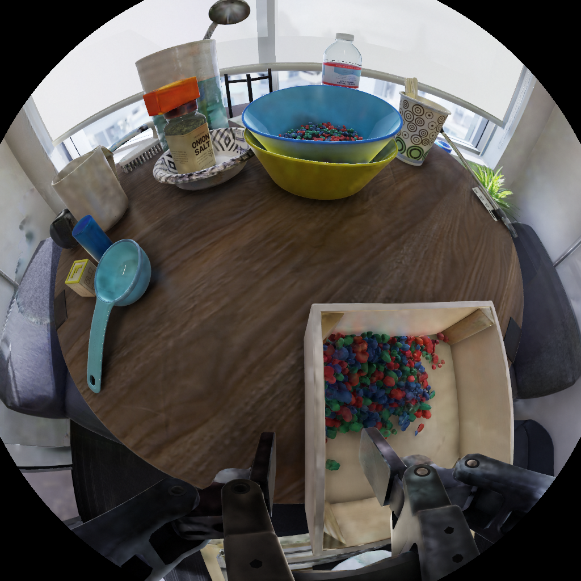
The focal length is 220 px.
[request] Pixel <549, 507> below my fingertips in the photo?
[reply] yes
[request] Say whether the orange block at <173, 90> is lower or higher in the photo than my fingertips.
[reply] higher
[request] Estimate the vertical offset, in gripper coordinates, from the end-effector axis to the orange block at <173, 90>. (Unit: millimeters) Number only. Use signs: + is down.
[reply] -292
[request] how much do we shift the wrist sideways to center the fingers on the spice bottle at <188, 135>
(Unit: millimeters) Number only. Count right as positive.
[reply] -133
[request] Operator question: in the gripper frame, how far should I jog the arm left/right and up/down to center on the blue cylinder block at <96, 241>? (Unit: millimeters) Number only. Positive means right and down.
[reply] [-214, -135]
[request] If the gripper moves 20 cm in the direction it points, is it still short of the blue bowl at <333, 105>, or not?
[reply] no
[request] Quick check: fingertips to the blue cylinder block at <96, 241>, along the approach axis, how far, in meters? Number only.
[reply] 0.061
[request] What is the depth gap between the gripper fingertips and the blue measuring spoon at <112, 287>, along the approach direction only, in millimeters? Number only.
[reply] 73
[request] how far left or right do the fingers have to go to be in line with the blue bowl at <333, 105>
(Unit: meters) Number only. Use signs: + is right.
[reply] 0.045
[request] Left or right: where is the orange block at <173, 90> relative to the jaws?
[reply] left
